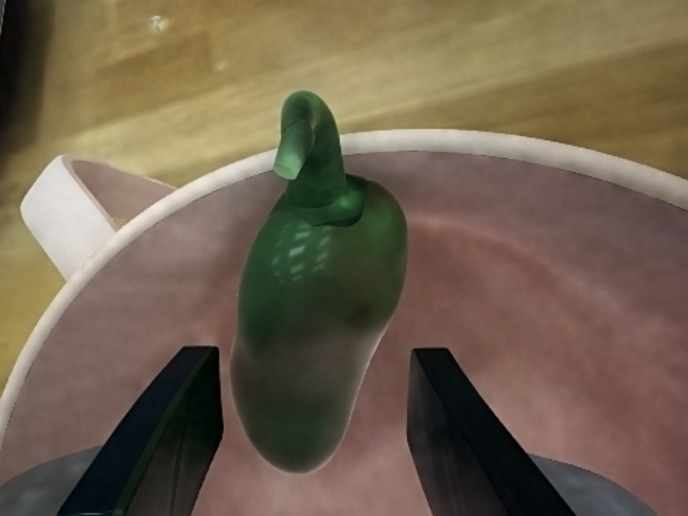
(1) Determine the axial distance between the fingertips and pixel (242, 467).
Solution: 38mm
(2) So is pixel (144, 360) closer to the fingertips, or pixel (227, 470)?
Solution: pixel (144, 360)
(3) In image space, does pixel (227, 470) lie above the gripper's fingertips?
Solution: no
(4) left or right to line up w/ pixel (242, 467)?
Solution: left
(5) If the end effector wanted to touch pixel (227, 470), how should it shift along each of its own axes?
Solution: 29mm to the left, 53mm down, 34mm forward
